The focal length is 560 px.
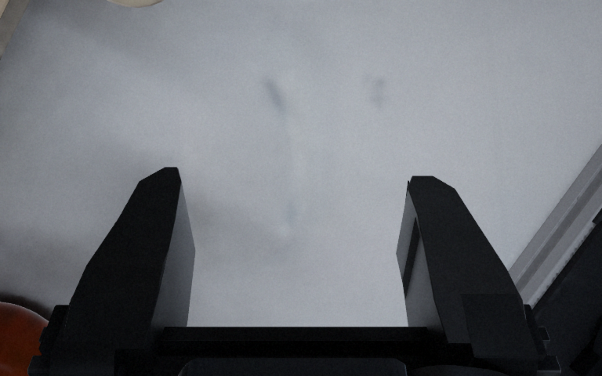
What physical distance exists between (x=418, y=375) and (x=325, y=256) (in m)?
0.144

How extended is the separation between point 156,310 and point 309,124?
115mm

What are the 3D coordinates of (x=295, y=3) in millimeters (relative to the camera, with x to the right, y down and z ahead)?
(-2, -61, 184)

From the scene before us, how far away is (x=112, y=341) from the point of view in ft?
0.323

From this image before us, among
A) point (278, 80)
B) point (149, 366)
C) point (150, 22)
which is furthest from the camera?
point (278, 80)

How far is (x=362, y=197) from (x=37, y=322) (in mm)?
127

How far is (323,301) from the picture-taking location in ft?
0.798

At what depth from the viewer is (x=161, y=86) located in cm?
18.1

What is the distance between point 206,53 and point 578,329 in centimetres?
21.9

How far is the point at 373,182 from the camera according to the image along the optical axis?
0.225 meters

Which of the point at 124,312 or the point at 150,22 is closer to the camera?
the point at 124,312

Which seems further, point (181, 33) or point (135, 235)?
point (181, 33)

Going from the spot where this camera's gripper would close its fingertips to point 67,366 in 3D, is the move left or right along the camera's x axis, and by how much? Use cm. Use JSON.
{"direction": "left", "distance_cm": 3.9}

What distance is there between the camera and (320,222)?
225 mm

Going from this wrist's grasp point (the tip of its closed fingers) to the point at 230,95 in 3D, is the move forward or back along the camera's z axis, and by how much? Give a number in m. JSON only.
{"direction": "forward", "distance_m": 0.049}

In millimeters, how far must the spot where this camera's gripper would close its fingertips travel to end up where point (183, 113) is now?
67

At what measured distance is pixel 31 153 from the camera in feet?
0.582

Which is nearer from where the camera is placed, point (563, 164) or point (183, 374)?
point (183, 374)

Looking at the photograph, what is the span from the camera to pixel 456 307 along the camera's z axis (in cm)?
10.3

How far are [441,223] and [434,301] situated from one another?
0.021 metres

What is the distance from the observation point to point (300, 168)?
0.693ft

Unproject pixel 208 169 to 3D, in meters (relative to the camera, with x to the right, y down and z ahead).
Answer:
(-0.033, -0.007, 0.199)

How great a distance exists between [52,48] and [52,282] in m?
0.083

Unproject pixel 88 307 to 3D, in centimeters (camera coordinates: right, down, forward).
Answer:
(-3.9, 2.2, 10.3)

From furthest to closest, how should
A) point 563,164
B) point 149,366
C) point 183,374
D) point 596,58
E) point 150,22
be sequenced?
point 563,164 → point 596,58 → point 150,22 → point 149,366 → point 183,374

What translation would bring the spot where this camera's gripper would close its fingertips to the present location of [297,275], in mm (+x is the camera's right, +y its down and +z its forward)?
(0, 31, 91)

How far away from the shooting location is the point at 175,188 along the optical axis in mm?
127
